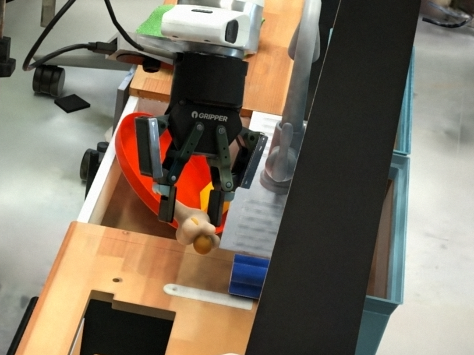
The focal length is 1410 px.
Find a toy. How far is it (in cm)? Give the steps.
Position in the image: (195, 231)
Edge pixels: (185, 245), (203, 211)
Span in the image = √((203 - 185)² + (245 - 211)²) = 38 px
Physical span ≈ 4.0 cm
Distance = focal length × physical span / span in the image = 1410 × 4.0 / 38 = 148.4 cm
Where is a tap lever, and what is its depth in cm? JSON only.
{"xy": [285, 160], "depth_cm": 156.6}
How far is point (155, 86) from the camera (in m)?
1.809
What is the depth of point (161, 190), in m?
1.398
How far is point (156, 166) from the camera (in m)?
1.385
